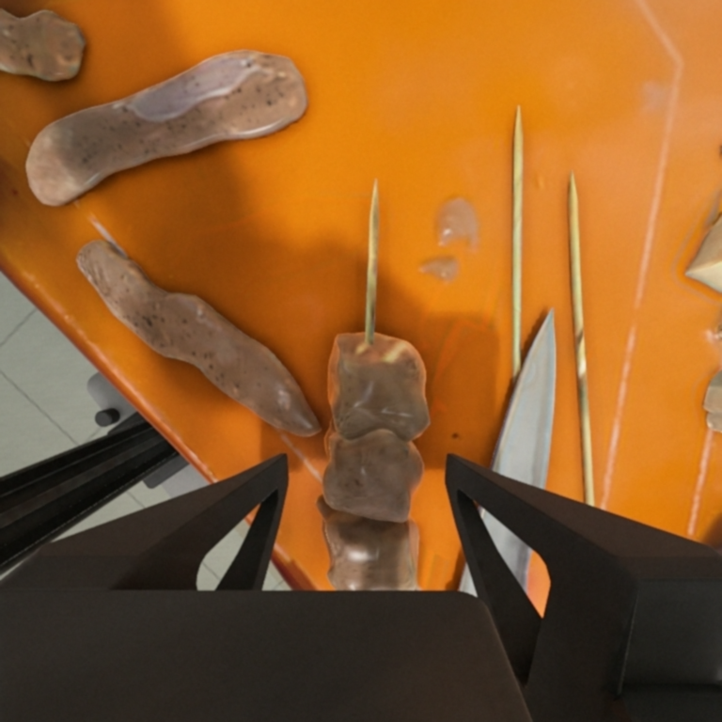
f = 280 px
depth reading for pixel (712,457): 0.144m
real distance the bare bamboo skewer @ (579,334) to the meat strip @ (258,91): 0.180m
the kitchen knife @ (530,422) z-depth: 0.136m
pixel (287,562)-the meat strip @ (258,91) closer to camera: The meat strip @ (258,91)
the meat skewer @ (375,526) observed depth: 0.112m
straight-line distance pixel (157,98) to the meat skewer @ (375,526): 0.203m
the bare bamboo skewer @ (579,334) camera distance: 0.134m
